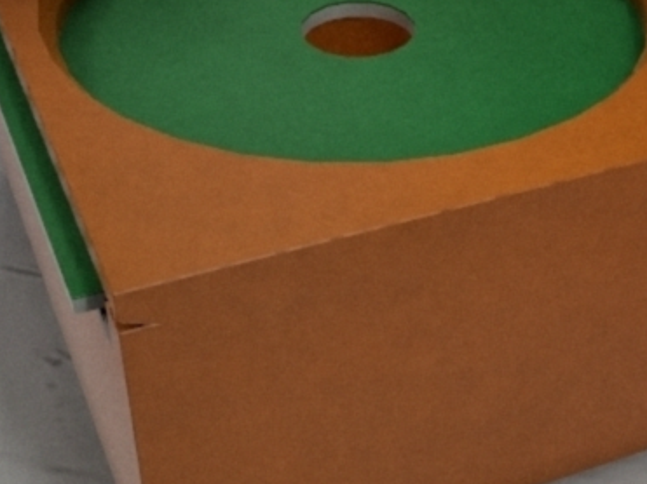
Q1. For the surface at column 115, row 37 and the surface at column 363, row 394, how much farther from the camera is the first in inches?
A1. 1.9 in

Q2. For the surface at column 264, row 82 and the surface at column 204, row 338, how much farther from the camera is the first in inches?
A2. 2.1 in

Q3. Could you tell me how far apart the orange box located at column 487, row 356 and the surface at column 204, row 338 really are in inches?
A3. 2.2 in

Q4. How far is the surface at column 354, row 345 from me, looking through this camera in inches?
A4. 9.6 in

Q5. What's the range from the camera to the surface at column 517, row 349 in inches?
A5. 10.2 in

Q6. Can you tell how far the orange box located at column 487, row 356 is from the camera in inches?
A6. 10.1 in

